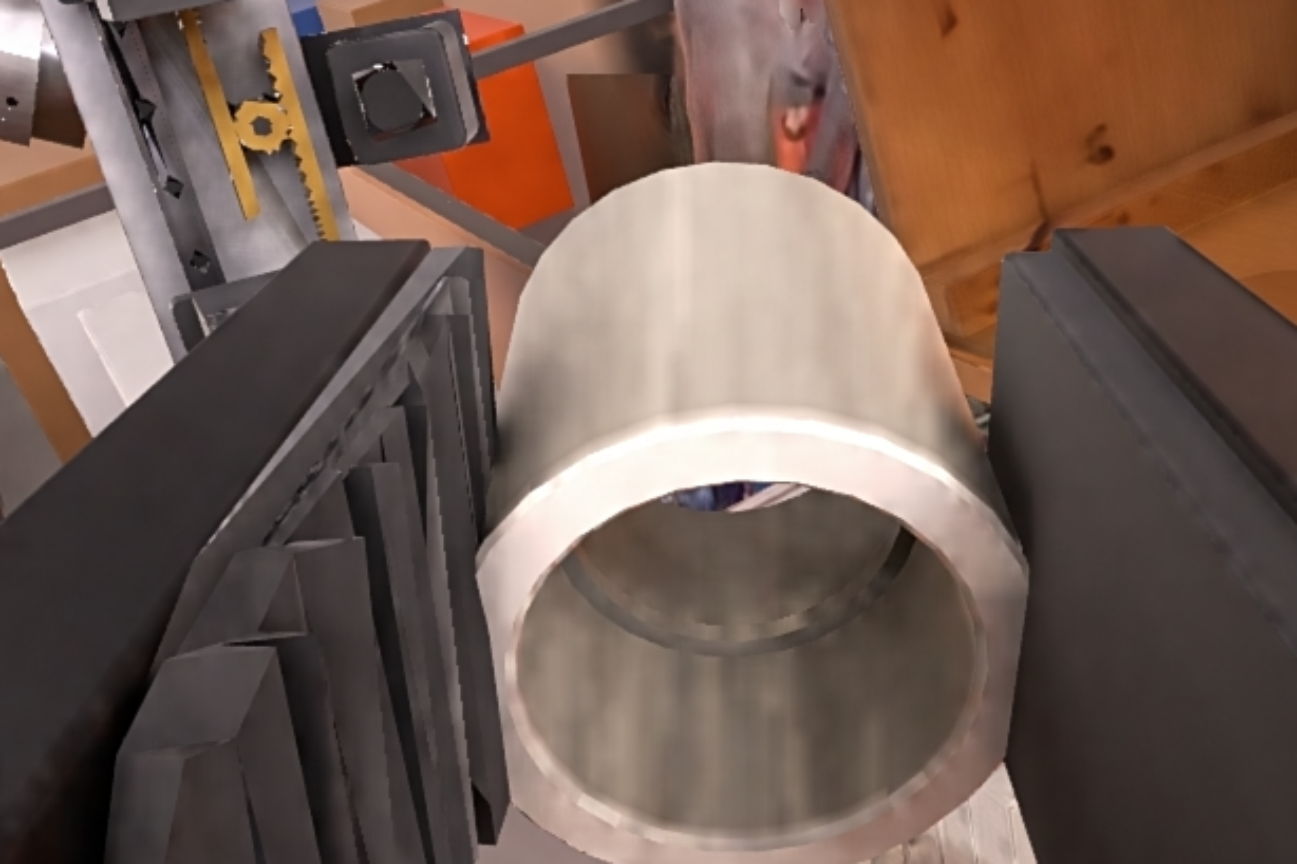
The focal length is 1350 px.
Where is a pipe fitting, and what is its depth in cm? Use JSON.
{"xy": [691, 750], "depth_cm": 8.6}
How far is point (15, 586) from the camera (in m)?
0.04
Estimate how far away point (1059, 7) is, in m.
0.55
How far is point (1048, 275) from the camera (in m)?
0.07
